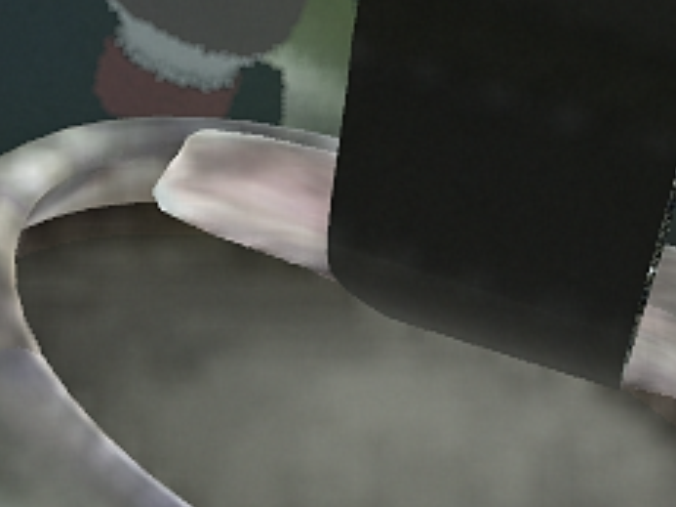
Between pixel <671, 373> and pixel <437, 98>, which is nearer the lens?
Pixel <437, 98>.
How far from the camera would you say pixel <276, 183> is, in centimeters?
24.5 cm.
How much depth separates pixel <36, 490> from pixel <381, 476>, in centimeters?
4.6 cm.
Which is nearer to us in this shot, pixel <127, 443> or pixel <633, 315>?
Pixel <633, 315>.
Using depth, how far is pixel <671, 373> from pixel <437, 98>, in centimeters?
4.4 cm.
